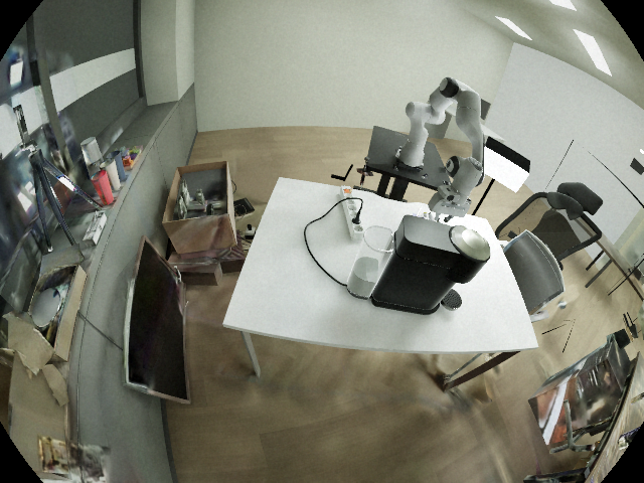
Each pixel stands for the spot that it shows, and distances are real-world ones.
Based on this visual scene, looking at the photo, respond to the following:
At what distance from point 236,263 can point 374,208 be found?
0.982m

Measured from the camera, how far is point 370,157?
1497mm

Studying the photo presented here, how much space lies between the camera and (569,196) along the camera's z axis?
4.271ft

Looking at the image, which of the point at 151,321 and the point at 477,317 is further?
the point at 151,321

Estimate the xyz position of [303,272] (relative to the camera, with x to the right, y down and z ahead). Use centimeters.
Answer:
(-6.3, 10.4, 85.2)

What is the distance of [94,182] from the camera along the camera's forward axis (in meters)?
0.744

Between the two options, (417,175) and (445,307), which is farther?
(417,175)

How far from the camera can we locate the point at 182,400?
97.0 cm

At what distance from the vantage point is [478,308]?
2.717 feet

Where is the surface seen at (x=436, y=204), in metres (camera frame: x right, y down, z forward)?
(0.435, -0.140, 0.895)

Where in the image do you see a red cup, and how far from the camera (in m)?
[104,192], 0.805 m

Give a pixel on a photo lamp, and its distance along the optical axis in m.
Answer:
(499, 161), 1.165 m

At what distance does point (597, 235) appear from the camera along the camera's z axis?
3.650 feet

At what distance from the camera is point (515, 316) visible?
0.814 metres

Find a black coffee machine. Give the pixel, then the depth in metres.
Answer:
(426, 283), 0.688 metres

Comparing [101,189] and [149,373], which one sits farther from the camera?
[149,373]

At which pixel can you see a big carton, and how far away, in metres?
(206, 195), 1.533 metres

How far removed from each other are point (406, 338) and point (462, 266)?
0.288 metres

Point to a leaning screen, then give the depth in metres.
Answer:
(161, 314), 1.134 metres

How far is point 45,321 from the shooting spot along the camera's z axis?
0.393 m

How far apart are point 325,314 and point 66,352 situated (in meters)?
0.821

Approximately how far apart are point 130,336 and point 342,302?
91.2 cm
